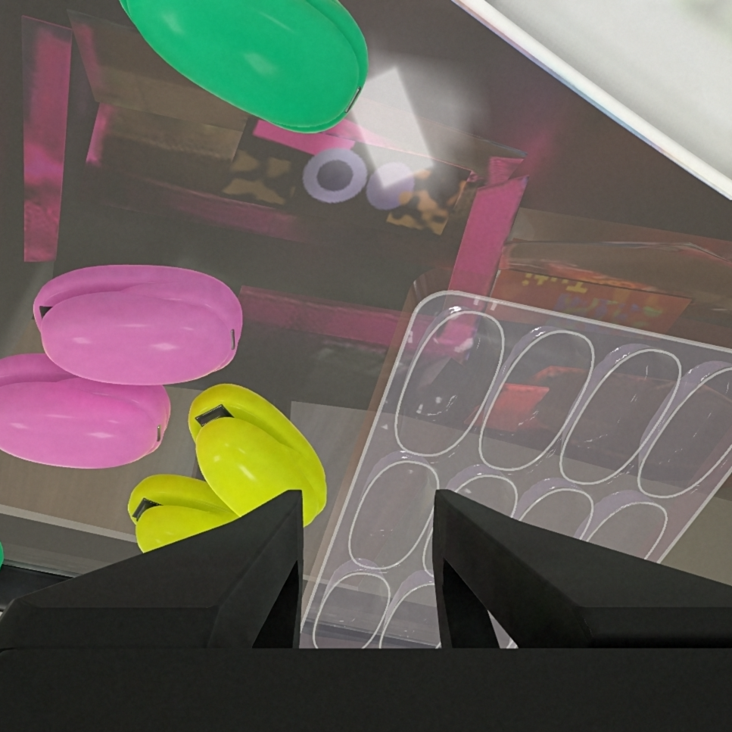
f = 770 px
Robot: what's my move to the spot at (47,303) in my own frame, on all axes? No need to be exact.
0.09 metres left, 0.02 metres up, 0.09 metres forward
Please give the three-axis offset from the jaws to the pink oval block seen at (169,325). No need to be exact.
0.05 metres left, 0.01 metres up, 0.08 metres forward
How far does the yellow oval block seen at (252,468) sit from the gripper fingertips? No need to be exact.
about 0.10 metres
does the tool need to go right to center on the spot at (102,269)
Yes or no?
no
How far ahead along the tool axis is the spot at (102,269) from the TCP? No need to be exact.
about 0.09 metres
Would you say the spot at (169,490) is left or right of the gripper?
left
how far till the fingertips are even with the spot at (169,490)
No need to be exact.
about 0.11 metres
